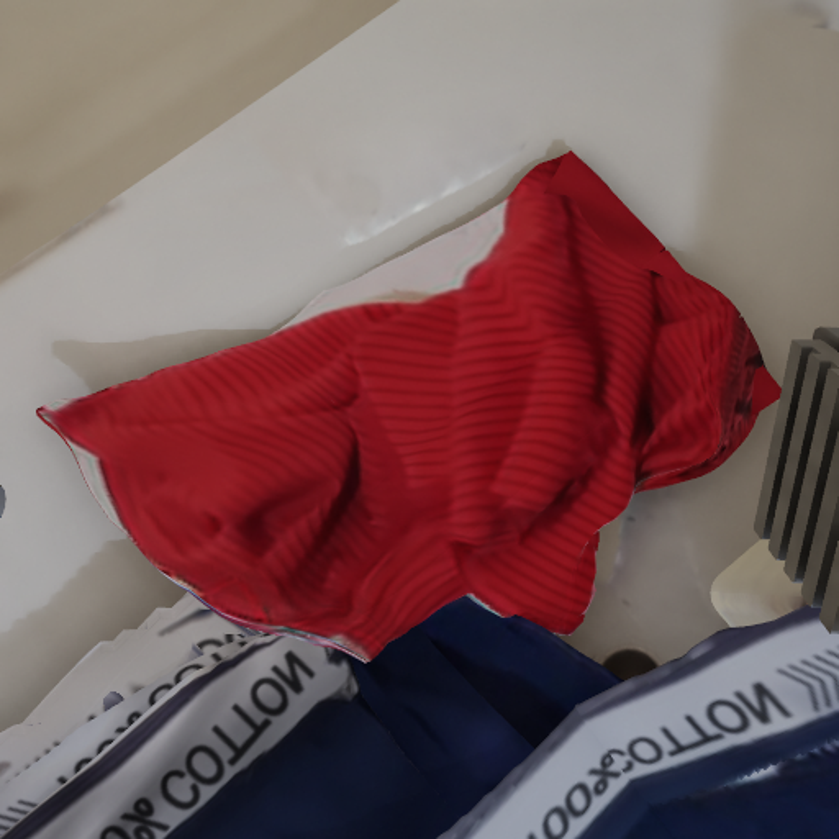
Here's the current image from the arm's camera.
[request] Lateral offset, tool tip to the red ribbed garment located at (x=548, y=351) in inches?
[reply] Maybe 2.2 in right.
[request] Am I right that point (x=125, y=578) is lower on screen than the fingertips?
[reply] Yes.
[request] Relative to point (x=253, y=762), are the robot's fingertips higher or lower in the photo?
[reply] In the photo, the robot's fingertips appear higher than point (x=253, y=762).
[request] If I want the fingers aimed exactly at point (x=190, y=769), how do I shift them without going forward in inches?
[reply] Move 2.5 in left and 6.9 in down.
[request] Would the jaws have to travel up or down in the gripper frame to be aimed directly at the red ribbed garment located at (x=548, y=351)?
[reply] For pointing at the red ribbed garment located at (x=548, y=351), the required vertical shift in gripper coordinates is down.
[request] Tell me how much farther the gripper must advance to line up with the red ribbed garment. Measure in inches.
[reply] Around 8.3 in to go.
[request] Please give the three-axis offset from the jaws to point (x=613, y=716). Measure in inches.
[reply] The fingertips need to go 2.8 in right, 6.7 in down and 5.5 in forward.
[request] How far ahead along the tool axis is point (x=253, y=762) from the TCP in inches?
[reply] Around 5.1 in forward.
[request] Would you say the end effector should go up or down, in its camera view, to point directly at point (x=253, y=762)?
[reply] Head down to aim at point (x=253, y=762).
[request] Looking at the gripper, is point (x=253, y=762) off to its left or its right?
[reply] For point (x=253, y=762), it's left.
